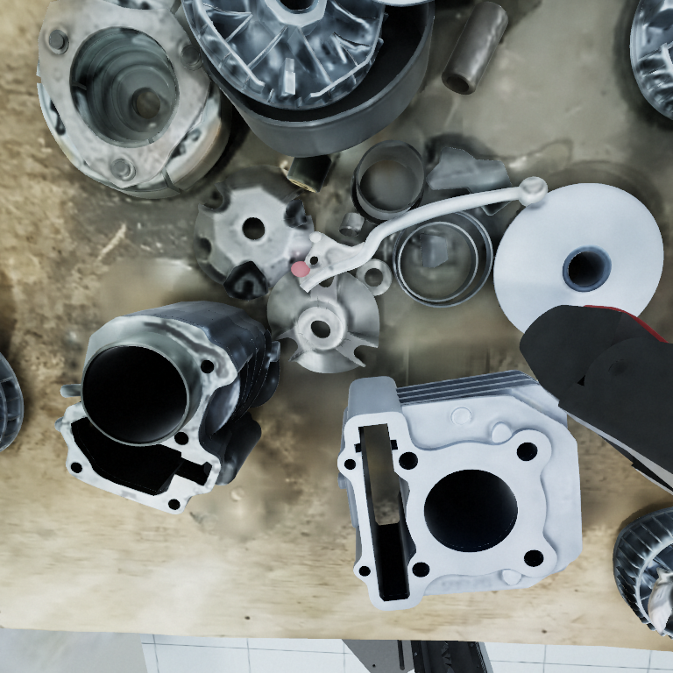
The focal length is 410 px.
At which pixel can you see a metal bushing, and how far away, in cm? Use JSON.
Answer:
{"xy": [471, 57], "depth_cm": 25.0}

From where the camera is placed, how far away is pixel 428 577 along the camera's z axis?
0.234 metres

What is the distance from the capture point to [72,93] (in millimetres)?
259

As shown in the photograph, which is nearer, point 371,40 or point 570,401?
point 570,401

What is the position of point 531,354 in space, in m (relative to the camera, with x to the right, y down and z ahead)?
(0.076, 0.007, 0.160)

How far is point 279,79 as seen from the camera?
24.2 centimetres

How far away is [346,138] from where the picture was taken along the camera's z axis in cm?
24.0

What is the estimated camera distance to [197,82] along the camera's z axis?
0.252 metres

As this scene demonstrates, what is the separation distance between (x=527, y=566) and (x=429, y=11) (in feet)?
1.014

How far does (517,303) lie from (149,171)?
25.7cm

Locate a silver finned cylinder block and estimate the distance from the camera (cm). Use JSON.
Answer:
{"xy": [523, 508], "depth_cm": 22.3}

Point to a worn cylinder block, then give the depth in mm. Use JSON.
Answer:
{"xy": [151, 397], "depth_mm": 286}

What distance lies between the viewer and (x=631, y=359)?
0.112 meters

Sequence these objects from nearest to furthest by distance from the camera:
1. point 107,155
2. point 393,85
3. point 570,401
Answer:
point 570,401
point 393,85
point 107,155

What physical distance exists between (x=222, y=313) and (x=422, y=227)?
0.149 metres

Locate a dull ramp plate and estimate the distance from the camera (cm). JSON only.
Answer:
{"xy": [275, 209], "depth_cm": 28.4}

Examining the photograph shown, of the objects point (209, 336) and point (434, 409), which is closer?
point (434, 409)

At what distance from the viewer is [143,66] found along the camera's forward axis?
0.898ft

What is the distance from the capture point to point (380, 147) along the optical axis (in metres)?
0.249

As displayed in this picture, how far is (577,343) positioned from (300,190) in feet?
0.682

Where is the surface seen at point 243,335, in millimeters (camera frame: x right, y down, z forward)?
(-61, -1, 268)

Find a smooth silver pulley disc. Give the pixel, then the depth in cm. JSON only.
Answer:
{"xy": [633, 233], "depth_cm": 26.0}
